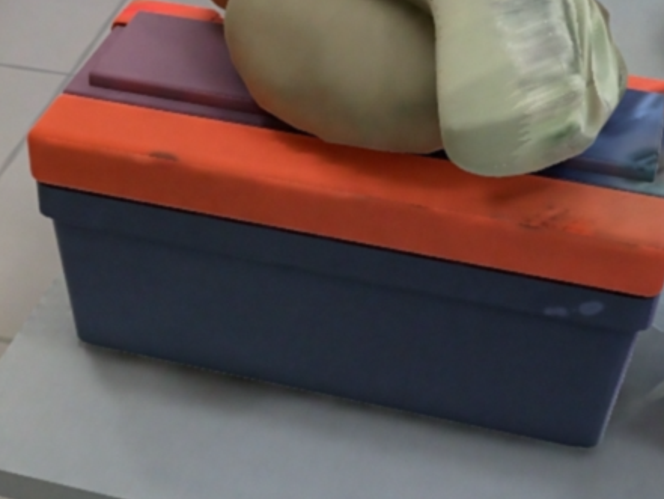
The z-distance from the camera to the point at (x=571, y=251) is 80.8 centimeters.
From the lens, the point at (x=593, y=133) is about 82.2 centimeters away.
Going straight from the point at (x=621, y=187) to the point at (x=648, y=275) covers 6.5 centimeters.
The estimated distance from the point at (x=493, y=281) to the point at (x=363, y=83) is 14.0 centimeters.
As the crow flies, the point at (x=593, y=133) to the point at (x=655, y=89) is 13.4 centimeters.
Measured from the camera, the point at (x=655, y=89) is 93.5 centimeters away.
